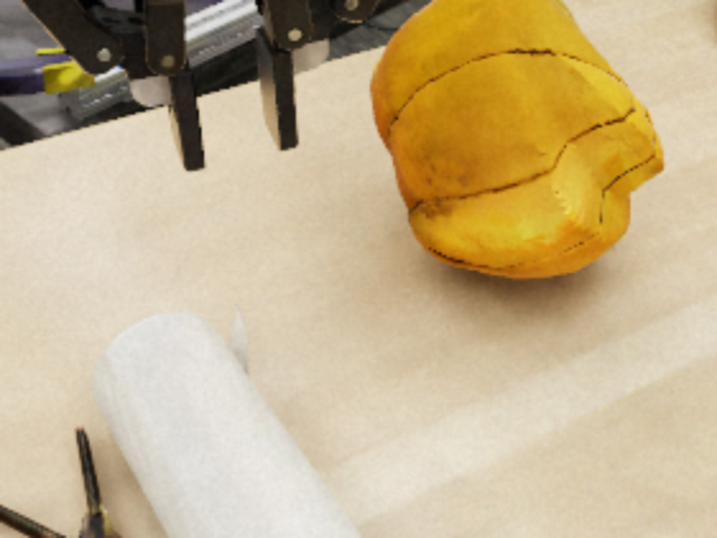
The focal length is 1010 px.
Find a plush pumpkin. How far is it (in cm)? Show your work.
Location: (478, 177)
Edge pixels: (411, 17), (596, 259)
Size in pixels = sqrt((596 - 411)**2 + (259 - 17)**2) = 305 px
Actual size ~ 13.2 cm
Depth = focal length * actual size / size in pixels = 1010 * 13.2 / 305 = 43.7 cm
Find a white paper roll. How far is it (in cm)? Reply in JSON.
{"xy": [236, 495], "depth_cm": 32.3}
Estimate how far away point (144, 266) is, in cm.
48.2
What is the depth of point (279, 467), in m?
0.332
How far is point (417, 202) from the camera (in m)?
0.450
